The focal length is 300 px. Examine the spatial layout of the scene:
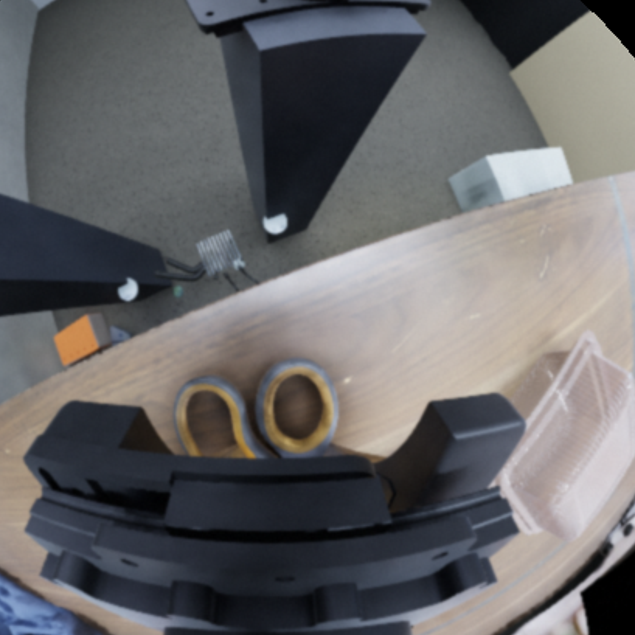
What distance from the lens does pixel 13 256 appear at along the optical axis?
0.808ft

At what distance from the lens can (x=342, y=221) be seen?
3.373 ft

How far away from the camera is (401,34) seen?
0.514 ft

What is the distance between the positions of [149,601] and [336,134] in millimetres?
410

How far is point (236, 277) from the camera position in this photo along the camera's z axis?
3.241ft

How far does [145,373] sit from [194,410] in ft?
0.117

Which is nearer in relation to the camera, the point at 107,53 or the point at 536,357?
the point at 536,357

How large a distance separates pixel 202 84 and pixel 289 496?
136.5cm

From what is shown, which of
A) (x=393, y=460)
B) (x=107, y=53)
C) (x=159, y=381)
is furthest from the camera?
(x=107, y=53)

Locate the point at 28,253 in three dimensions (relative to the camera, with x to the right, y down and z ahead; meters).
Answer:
(-0.408, -0.098, 0.281)

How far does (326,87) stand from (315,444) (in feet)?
0.921

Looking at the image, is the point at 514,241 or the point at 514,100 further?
the point at 514,100

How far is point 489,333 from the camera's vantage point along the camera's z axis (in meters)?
0.179

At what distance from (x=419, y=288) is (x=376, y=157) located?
105.8 centimetres

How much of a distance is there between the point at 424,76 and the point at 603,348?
1.426m

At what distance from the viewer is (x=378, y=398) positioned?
0.169m

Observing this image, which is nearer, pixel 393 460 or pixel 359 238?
pixel 393 460

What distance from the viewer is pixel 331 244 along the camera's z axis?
40.50 inches

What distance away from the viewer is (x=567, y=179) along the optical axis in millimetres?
887

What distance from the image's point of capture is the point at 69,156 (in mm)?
824

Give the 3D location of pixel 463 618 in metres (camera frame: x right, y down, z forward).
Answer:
(0.215, 0.402, 0.227)

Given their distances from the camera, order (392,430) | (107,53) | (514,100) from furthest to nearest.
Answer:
1. (514,100)
2. (107,53)
3. (392,430)

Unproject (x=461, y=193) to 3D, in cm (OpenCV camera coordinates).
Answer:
(58.1, -49.2, 104.0)
